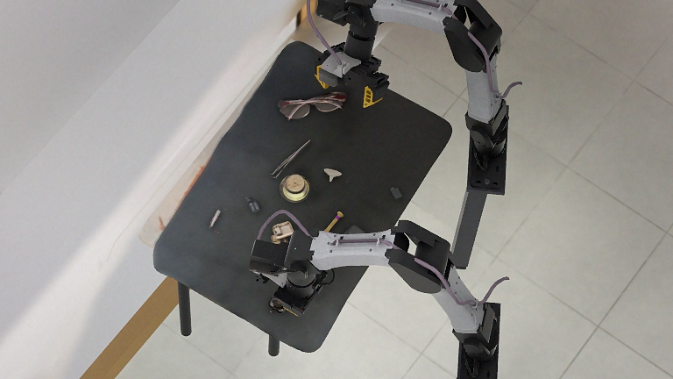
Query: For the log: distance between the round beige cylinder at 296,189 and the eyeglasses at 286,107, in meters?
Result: Roughly 0.21 m in a straight line.
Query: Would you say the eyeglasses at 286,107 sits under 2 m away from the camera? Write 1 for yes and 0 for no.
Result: 0
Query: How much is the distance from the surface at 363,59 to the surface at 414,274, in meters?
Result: Best guess: 0.58 m.
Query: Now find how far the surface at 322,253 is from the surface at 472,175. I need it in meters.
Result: Somewhere around 0.56 m.
